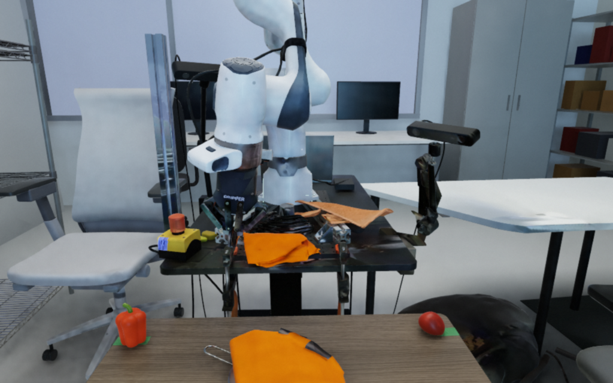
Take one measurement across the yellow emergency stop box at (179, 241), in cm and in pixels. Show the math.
Real size ≈ 11.0 cm
Edges: (179, 213), (179, 260)
Size in pixels = 260 - 213 = 47 px
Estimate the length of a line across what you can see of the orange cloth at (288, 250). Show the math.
Real size ≈ 17.4 cm
Edges: (244, 249), (318, 251)
Size in pixels = sqrt((318 - 244)^2 + (251 - 249)^2) = 74 px
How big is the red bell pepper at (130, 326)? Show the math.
Real size ≈ 7.1 cm
Edges: (130, 306), (130, 347)
Size in pixels = 347 - 306 = 41 px
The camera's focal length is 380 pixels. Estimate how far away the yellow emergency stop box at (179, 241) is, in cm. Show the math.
Depth = focal length * real size / size in pixels = 380 * 11.0 / 47 = 88.9 cm
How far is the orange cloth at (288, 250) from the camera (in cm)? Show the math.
Depth = focal length * real size / size in pixels = 380 * 17.4 / 74 = 89.4 cm
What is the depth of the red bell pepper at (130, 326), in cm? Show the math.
Depth = focal length * real size / size in pixels = 380 * 7.1 / 41 = 65.8 cm
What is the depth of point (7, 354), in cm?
171.0
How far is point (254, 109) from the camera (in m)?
0.64
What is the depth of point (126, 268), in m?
1.36
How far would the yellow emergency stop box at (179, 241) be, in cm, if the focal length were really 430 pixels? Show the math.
Depth = focal length * real size / size in pixels = 430 * 11.0 / 47 = 100.6 cm
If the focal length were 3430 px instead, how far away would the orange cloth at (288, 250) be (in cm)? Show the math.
Depth = focal length * real size / size in pixels = 3430 * 17.4 / 74 = 806.5 cm
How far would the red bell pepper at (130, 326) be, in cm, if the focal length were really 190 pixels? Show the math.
Depth = focal length * real size / size in pixels = 190 * 7.1 / 41 = 32.9 cm
